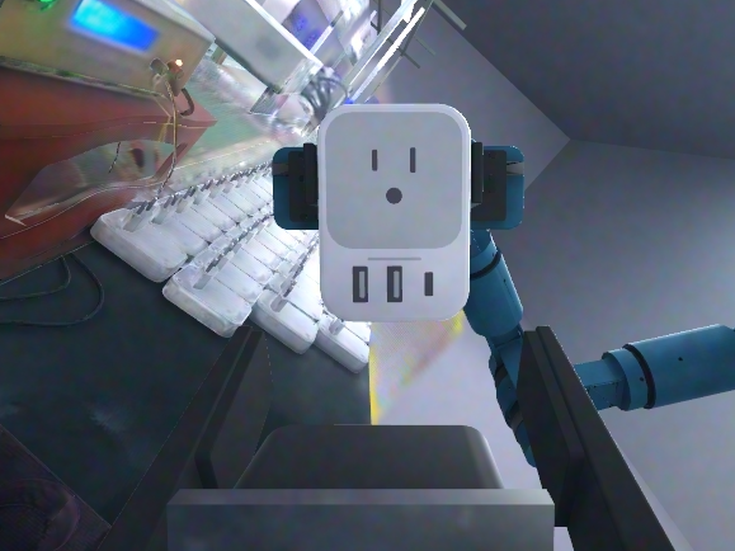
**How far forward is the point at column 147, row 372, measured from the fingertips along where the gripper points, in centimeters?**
20.1 cm

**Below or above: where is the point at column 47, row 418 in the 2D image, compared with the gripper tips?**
Below

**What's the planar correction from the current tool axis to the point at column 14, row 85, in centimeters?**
27.4 cm to the left / 3.5 cm up

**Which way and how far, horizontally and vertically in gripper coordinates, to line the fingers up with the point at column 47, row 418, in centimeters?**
22.4 cm to the left / 14.5 cm down

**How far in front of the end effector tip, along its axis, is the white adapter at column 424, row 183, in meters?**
0.074 m

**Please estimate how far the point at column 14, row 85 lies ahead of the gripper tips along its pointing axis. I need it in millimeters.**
257 mm

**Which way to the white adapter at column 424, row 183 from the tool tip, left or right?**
Right

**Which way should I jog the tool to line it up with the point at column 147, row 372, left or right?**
Left

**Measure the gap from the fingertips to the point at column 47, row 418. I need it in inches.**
11.5 in

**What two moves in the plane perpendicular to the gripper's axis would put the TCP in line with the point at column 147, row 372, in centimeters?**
20.7 cm to the left / 17.9 cm down

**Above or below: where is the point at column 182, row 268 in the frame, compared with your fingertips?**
Above

